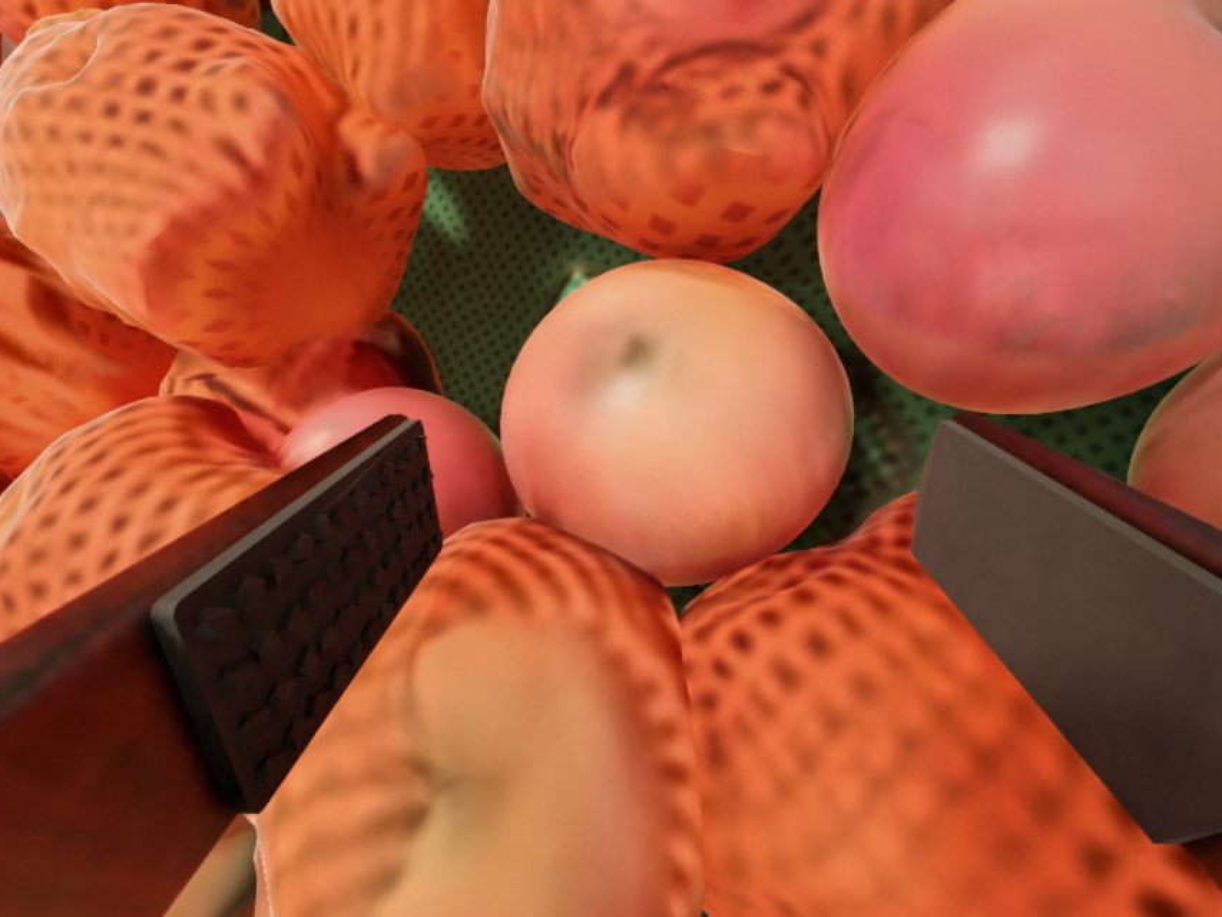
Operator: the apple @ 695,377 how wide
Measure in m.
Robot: 0.075 meters.
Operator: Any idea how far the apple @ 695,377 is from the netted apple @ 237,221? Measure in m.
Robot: 0.107 meters.
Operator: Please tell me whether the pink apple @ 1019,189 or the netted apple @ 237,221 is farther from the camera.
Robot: The netted apple.
